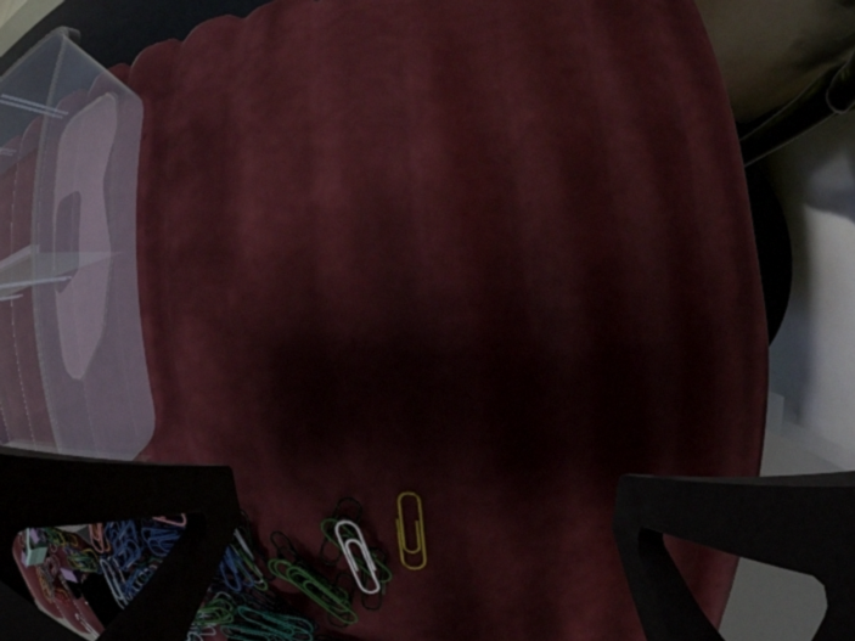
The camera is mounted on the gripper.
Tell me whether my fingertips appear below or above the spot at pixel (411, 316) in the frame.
Below.
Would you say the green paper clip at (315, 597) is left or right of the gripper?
left
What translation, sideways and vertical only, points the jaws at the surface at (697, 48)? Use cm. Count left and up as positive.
-8.9, +13.4
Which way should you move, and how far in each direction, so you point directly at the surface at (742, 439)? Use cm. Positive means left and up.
-10.4, +0.0
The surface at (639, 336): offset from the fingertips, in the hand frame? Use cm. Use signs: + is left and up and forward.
-6.1, +3.5, +3.2
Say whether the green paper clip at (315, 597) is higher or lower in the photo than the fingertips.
Lower.
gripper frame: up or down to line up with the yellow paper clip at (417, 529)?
down
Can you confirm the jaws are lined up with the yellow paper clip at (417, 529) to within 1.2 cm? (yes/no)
No.
